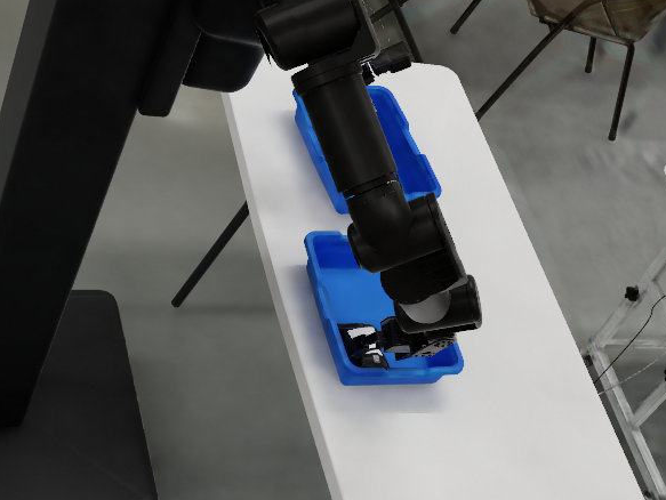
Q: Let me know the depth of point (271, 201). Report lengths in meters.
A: 2.40 m
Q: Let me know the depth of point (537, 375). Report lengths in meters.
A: 2.34 m
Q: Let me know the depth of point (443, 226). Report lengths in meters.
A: 1.63 m
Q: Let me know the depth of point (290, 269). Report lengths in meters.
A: 2.29 m
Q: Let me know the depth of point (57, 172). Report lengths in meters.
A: 1.91 m
